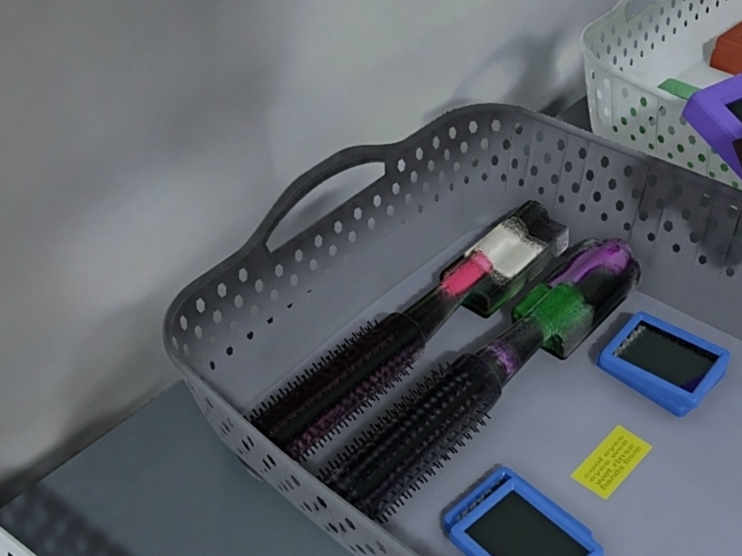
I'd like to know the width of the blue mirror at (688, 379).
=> 53 mm
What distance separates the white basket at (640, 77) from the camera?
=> 694 mm
